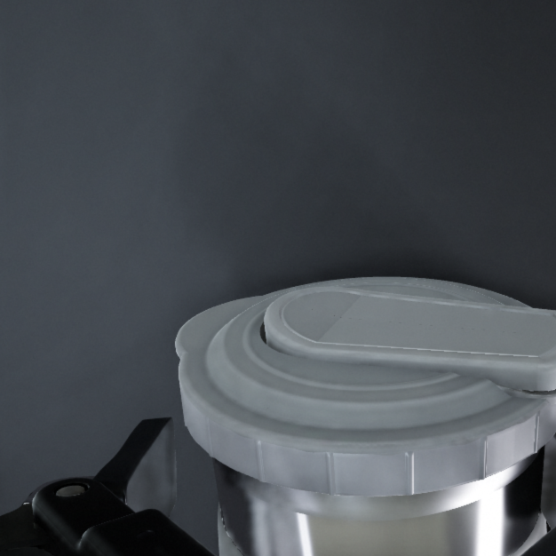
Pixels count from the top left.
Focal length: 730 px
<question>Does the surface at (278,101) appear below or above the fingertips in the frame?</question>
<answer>The surface at (278,101) appears above the fingertips in the frame.</answer>
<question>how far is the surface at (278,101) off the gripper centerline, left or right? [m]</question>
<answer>About 0.020 metres left.</answer>
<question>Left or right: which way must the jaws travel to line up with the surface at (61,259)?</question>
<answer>Left, no doubt.</answer>
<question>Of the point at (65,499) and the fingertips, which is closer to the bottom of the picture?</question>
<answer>The point at (65,499) is closer to the bottom edge than the fingertips.</answer>
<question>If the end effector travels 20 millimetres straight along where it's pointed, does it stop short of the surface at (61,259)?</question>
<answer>yes</answer>
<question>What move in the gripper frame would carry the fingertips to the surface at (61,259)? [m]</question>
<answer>It's 0.082 metres left, 0.041 metres up and 0.033 metres forward in the gripper's frame.</answer>
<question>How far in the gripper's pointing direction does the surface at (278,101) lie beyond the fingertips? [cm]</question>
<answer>About 2.2 centimetres along the axis.</answer>
